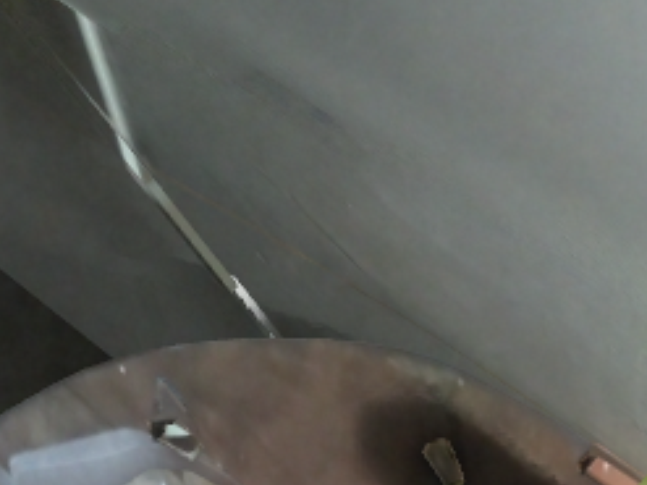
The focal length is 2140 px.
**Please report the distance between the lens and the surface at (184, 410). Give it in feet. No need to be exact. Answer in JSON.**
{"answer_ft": 6}

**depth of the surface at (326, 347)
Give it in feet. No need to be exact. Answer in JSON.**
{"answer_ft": 6}

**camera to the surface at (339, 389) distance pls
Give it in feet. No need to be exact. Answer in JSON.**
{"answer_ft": 6}

